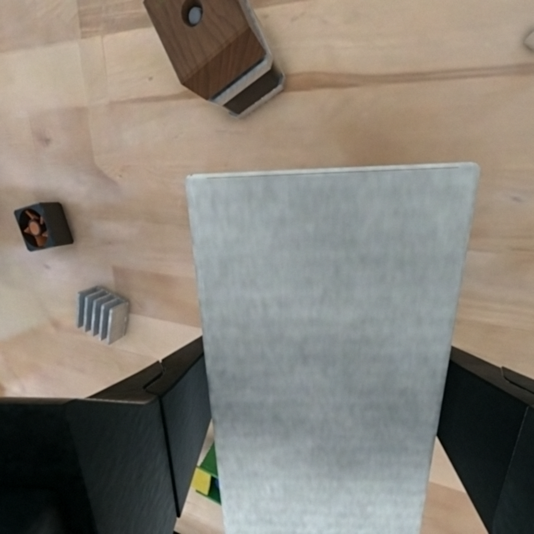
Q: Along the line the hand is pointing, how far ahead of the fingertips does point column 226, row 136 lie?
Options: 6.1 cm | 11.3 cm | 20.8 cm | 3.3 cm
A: 11.3 cm
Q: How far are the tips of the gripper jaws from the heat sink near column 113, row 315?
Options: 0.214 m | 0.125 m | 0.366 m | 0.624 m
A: 0.214 m
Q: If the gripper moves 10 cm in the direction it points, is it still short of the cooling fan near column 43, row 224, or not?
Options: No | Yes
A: Yes
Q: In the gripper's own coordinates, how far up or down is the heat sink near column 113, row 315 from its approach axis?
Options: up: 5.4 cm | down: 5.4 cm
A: down: 5.4 cm
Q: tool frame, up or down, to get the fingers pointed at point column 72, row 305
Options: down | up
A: down
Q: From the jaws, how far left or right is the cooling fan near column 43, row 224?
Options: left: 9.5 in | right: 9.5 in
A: left: 9.5 in
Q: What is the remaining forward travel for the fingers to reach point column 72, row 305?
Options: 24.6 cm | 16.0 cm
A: 16.0 cm
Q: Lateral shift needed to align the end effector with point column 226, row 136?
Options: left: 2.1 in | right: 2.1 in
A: left: 2.1 in
